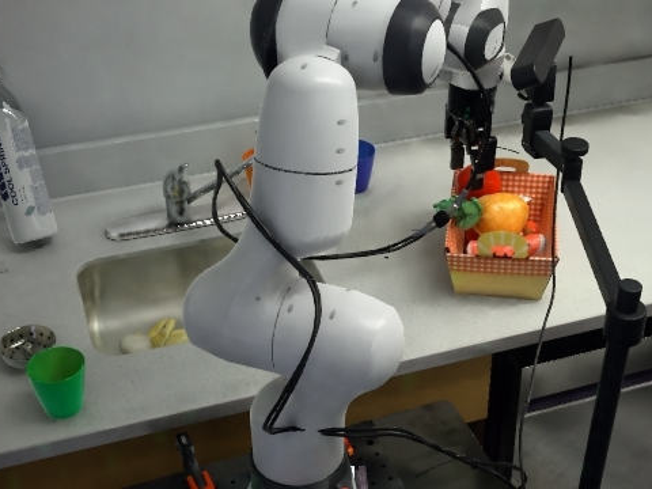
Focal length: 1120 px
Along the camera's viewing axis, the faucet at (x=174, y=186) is 1.9 m out.
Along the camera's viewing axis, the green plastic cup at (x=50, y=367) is 1.6 m out.
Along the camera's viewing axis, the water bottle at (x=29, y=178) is 1.9 m out.
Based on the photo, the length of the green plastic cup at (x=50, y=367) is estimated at 0.1 m.
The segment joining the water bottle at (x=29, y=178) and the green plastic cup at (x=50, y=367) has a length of 0.4 m.
